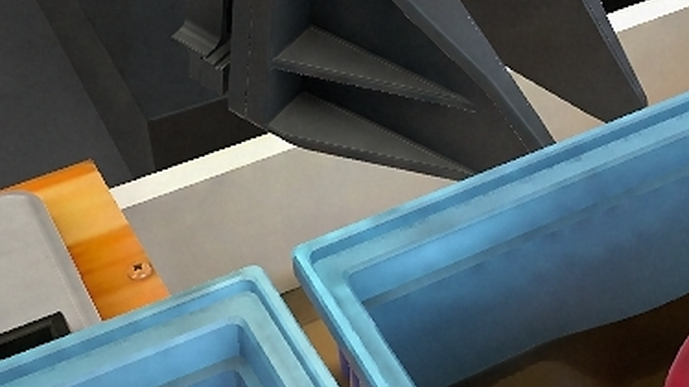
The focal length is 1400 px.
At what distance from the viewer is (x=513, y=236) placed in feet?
0.79

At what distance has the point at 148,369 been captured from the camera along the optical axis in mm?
220

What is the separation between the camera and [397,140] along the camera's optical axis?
342 mm

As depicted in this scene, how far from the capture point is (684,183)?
25.3 cm

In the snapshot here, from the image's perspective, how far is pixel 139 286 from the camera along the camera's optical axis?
17.97 inches

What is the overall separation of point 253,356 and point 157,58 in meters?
1.03

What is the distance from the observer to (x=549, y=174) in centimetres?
24.1

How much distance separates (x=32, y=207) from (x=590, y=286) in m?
0.26

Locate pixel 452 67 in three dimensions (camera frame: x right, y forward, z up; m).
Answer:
(0.025, 0.319, 0.029)

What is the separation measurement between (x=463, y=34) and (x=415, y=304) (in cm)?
9.2

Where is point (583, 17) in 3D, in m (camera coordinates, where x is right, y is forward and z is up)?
(0.059, 0.342, 0.043)

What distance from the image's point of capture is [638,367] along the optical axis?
0.26 m

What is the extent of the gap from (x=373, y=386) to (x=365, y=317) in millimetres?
16

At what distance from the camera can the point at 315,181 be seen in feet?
1.77

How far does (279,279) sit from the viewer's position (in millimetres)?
565

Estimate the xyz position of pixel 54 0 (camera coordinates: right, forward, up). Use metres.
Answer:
(-0.291, 1.432, 0.194)
